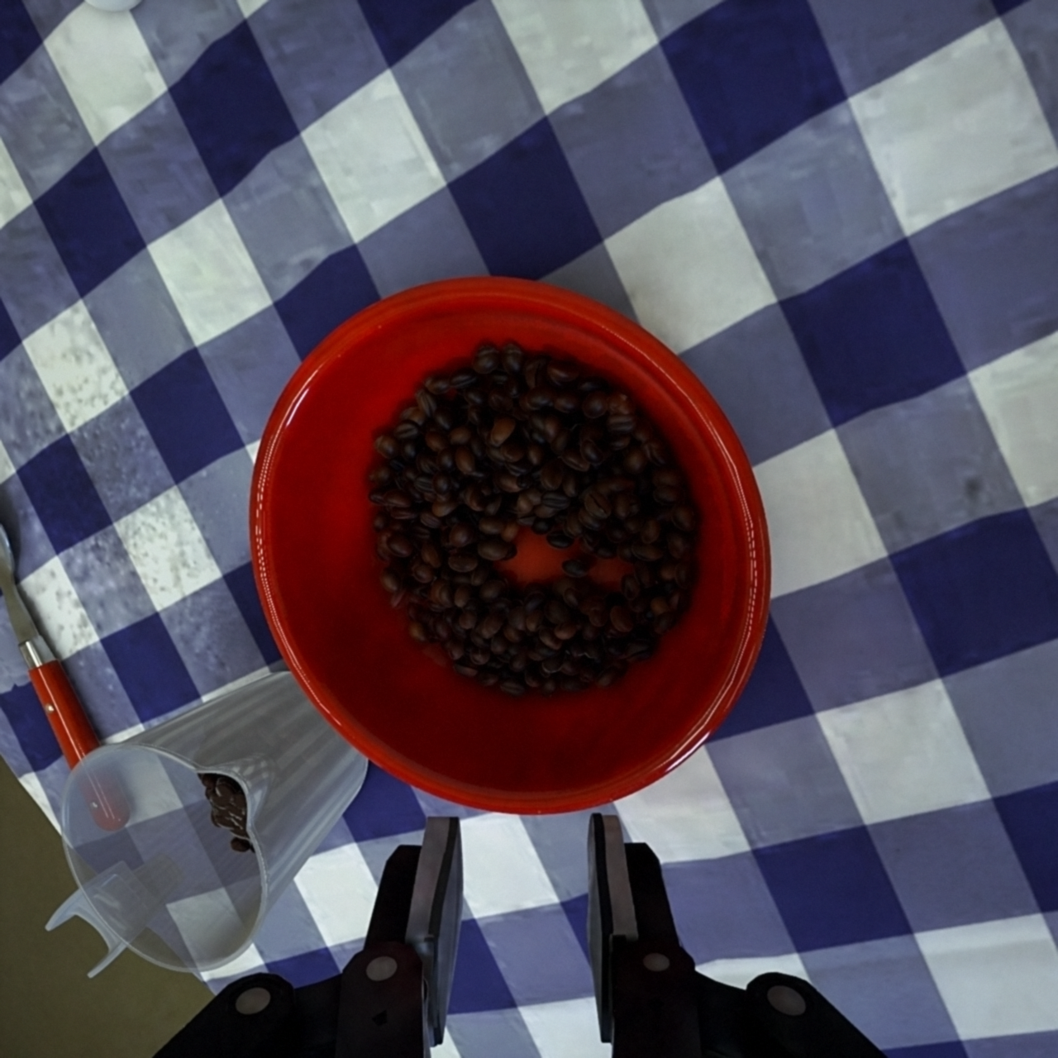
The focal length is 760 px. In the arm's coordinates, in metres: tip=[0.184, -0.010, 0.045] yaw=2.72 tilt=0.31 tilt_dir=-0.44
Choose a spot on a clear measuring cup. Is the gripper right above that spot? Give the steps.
Clear measuring cup: pixel (161, 869)
Spot straight below the gripper: (617, 667)
Offset right in the picture: about -0.163 m
Offset up in the picture: about -0.084 m
Picture right, in the arm's axes = (cos(yaw), sin(yaw)) = (cos(2.72), sin(2.72)) = (-0.912, 0.409)
Picture up, in the arm's axes = (-sin(yaw), cos(yaw)) = (-0.409, -0.912)
Move = offset right * picture right + offset up * picture up = -0.163 * (-0.912, 0.409) + (-0.084) * (-0.409, -0.912) = (0.183, 0.010) m
New position = tip + move = (0.184, -0.010) + (0.183, 0.010) = (0.367, 0.000) m
Distance to move = sqrt(0.183^2 + 0.010^2) = 0.183 m
Lined up (within 0.02 m)? 0.183 >= 0.02, so no
